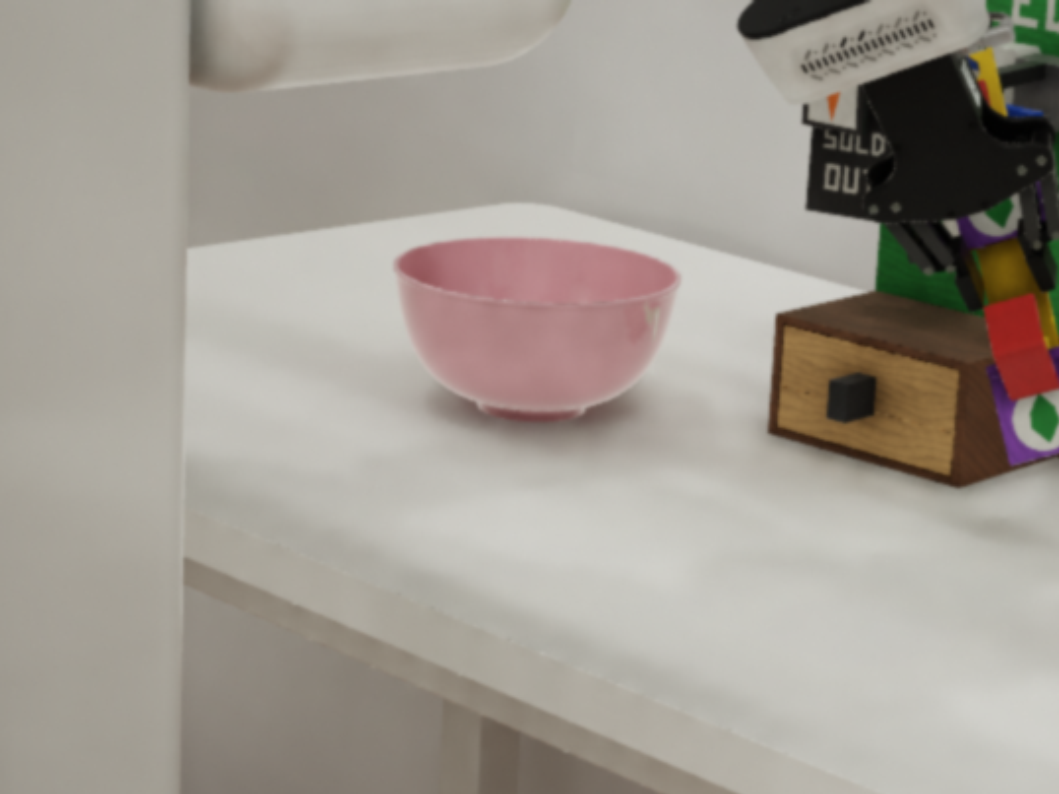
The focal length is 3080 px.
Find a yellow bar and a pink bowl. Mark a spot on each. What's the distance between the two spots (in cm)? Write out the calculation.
Yellow bar: pixel (1028, 355), depth ≈ 139.4 cm
Pink bowl: pixel (508, 345), depth ≈ 153.3 cm
Difference in the image plane ≈ 24.7 cm
Depth difference = 153.3 - 139.4 = 13.9 cm
Total distance = √(difference in the image plane² + depth difference²) = √(24.7² + 13.9²) = 28.3 cm
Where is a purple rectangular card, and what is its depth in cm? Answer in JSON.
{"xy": [1028, 428], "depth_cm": 140.7}
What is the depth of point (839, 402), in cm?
152.5
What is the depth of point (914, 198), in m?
1.375
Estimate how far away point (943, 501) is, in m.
1.501
